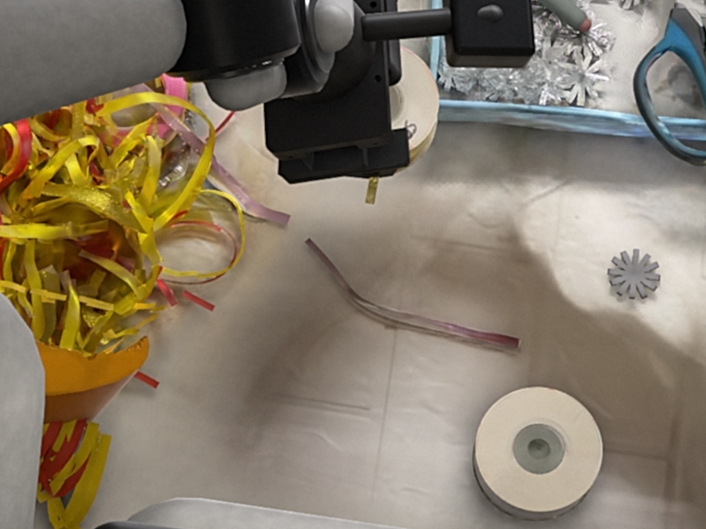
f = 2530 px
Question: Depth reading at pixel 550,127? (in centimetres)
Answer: 144 cm.

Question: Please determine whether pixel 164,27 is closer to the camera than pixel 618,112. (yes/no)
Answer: Yes.

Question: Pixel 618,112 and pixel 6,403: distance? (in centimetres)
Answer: 76 cm.

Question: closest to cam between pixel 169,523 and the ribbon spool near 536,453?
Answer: Pixel 169,523.

